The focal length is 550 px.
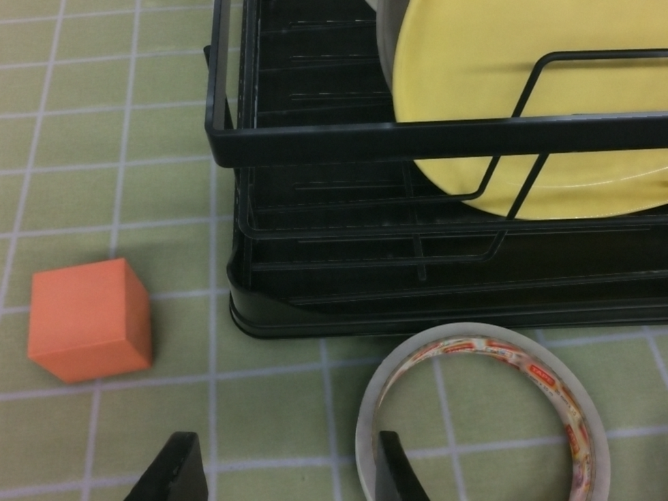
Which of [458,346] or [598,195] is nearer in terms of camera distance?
[458,346]

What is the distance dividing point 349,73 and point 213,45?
6.75 inches

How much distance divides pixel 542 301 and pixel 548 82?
0.089m

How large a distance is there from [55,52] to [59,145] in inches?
2.87

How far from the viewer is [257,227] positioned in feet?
0.793

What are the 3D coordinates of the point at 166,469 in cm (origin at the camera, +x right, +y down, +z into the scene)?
(-3.4, 4.5, 11.3)

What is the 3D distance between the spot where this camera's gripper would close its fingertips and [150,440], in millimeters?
109

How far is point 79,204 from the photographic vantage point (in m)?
0.273

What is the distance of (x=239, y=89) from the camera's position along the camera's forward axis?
29.0cm

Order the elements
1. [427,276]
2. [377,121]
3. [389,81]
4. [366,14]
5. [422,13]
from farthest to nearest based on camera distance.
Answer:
1. [366,14]
2. [377,121]
3. [427,276]
4. [389,81]
5. [422,13]

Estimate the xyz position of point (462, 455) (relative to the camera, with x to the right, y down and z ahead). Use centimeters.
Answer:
(5.0, 8.0, 21.6)

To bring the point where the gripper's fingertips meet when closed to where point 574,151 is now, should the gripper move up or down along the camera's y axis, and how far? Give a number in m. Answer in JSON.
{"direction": "up", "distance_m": 0.076}

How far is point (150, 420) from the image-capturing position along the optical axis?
0.222 meters

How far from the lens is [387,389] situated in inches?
8.83

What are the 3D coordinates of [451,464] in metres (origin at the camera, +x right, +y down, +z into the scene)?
(0.045, 0.083, 0.214)

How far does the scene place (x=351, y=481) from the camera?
0.211 m

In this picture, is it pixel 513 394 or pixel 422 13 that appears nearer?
pixel 422 13

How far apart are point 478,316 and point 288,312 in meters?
0.079

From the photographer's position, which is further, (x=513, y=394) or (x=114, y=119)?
(x=114, y=119)

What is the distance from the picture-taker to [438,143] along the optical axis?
134 millimetres

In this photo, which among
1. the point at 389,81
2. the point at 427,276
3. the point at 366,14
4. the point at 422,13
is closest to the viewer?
the point at 422,13

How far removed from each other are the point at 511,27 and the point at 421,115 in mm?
44

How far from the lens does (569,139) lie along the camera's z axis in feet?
0.445

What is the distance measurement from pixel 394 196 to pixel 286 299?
0.081 meters

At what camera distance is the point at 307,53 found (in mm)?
310

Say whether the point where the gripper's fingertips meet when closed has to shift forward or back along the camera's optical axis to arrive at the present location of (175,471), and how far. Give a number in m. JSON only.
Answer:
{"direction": "back", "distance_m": 0.020}

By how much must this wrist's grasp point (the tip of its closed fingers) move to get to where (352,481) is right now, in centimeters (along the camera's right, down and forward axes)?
(1.8, 3.8, 8.0)
